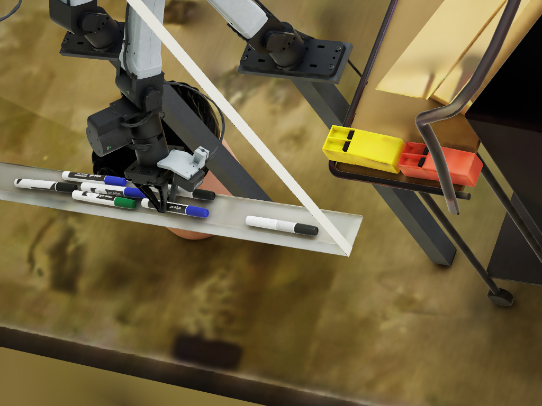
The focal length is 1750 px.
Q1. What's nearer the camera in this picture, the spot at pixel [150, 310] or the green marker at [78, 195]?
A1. The green marker at [78, 195].

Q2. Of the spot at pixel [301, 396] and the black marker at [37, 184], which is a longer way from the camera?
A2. The spot at pixel [301, 396].

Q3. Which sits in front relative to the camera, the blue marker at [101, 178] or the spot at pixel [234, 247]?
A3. The blue marker at [101, 178].

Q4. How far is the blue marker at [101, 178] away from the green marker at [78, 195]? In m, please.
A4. 0.05 m.

